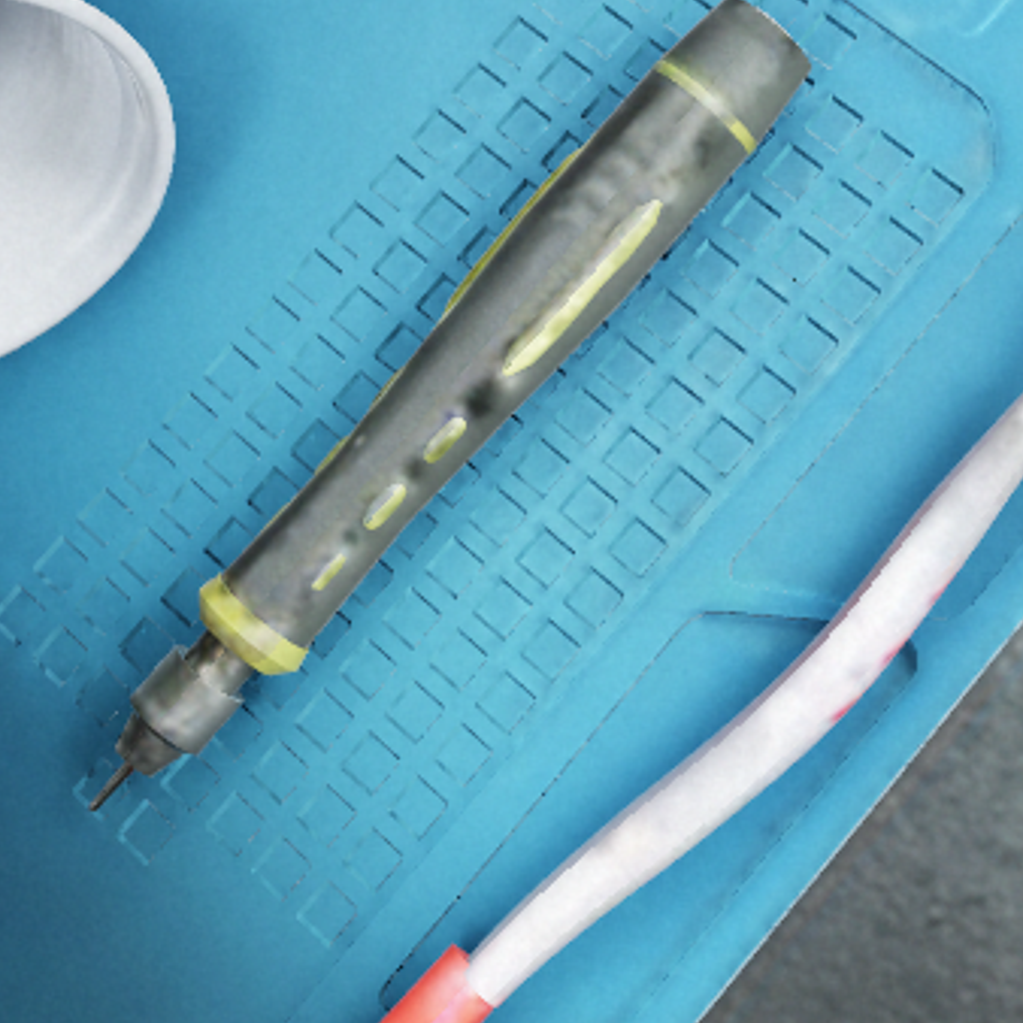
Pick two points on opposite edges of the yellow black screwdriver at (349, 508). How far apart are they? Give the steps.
Real span ~ 12.3 cm
Endpoints: (88, 807), (776, 21)
Apparent span = sqrt((776 - 88)**2 + (807 - 21)**2) = 1045 px
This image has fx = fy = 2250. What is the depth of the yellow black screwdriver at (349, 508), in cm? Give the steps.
Depth = focal length * real span / apparent span = 2250 * 12.3 / 1045 = 26.5 cm
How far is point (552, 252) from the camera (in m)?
0.264
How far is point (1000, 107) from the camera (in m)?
0.275
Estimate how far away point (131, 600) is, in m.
0.280
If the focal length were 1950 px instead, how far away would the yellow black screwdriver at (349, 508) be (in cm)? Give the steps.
Depth = focal length * real span / apparent span = 1950 * 12.3 / 1045 = 23.0 cm
